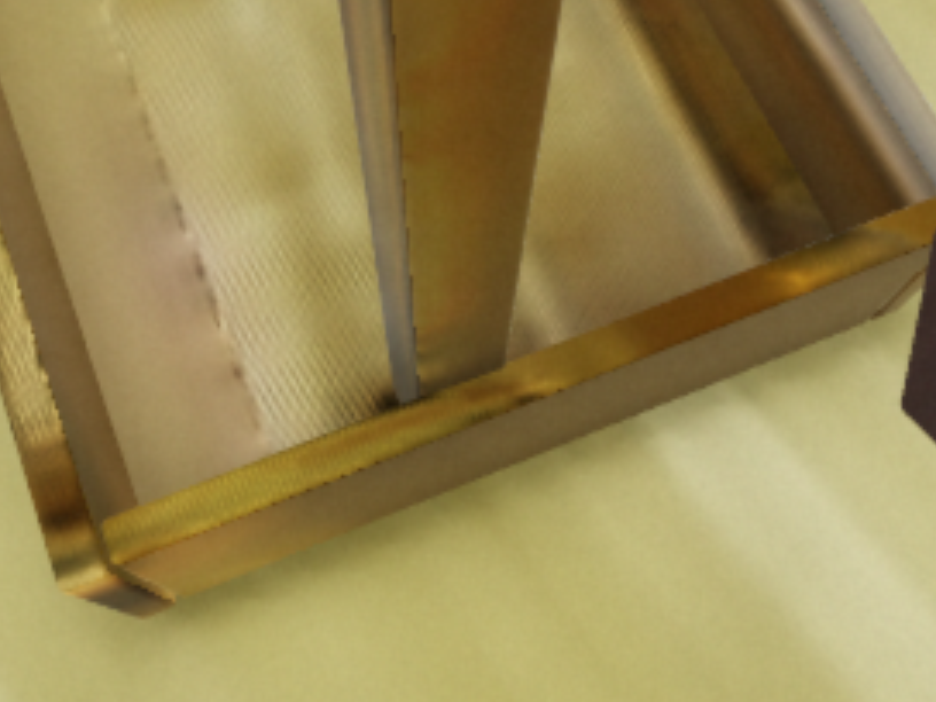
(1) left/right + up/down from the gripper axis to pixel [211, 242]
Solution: To line the gripper up with pixel [211, 242] in its own frame, it should move 0.043m to the left and 0.015m down.
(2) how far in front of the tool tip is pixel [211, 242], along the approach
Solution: For the fingertips to be even with pixel [211, 242], the arm must advance 0.088m.
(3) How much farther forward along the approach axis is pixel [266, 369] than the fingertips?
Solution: The approach-axis offset between the TCP and pixel [266, 369] is 0.071m.
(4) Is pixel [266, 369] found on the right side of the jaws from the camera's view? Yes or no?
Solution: No.
